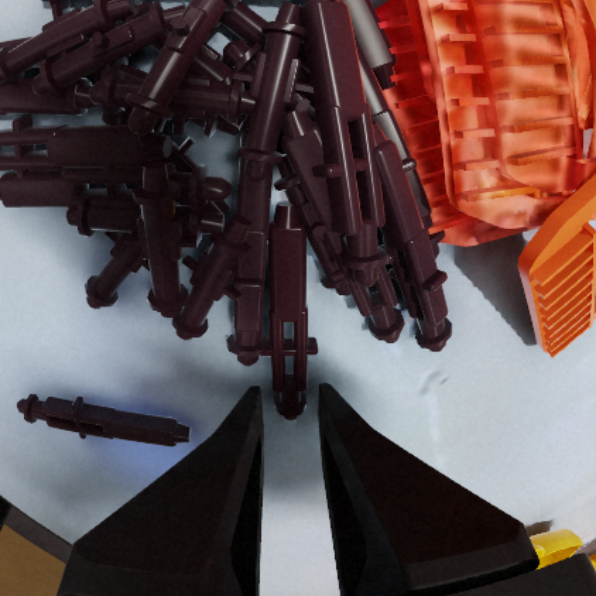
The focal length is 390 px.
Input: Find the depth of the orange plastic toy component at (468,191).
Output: 70 mm
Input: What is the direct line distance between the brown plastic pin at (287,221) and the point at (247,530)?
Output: 75 mm
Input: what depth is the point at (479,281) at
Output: 103 mm
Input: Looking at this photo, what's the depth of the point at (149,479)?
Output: 135 mm
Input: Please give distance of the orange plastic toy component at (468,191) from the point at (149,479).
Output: 146 mm
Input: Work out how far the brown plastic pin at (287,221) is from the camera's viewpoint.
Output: 86 mm
